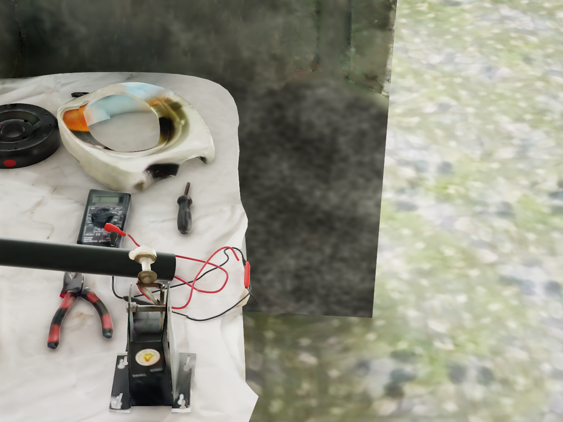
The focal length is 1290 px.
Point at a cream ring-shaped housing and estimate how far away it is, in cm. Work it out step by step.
Location: (189, 126)
Opposite edges: (75, 158), (195, 109)
Size in pixels = √((195 - 75)² + (158 - 109)²) = 130 px
Real size ≈ 23.1 cm
Distance from the camera = focal length · real size / size in pixels = 1290 · 23.1 / 130 = 229.2 cm
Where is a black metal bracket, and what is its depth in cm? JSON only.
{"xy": [160, 386], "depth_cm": 171.0}
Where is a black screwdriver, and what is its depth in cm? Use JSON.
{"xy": [183, 201], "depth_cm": 206.2}
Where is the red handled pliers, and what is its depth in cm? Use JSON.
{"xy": [75, 292], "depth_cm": 189.1}
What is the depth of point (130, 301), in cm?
164.8
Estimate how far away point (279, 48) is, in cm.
246.9
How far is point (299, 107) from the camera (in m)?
2.55
